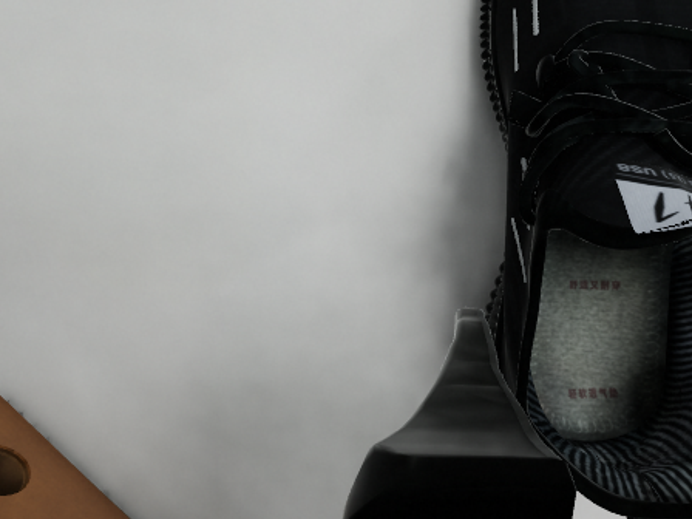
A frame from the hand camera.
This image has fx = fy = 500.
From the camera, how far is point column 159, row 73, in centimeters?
approx. 24.7 centimeters

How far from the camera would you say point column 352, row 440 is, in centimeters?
approx. 25.0 centimeters

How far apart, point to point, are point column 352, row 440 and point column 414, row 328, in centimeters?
approx. 6.5 centimeters

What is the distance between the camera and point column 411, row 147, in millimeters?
approx. 234 millimeters

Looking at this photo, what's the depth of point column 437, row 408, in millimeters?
approx. 69 millimeters

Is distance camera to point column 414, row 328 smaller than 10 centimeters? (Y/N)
N

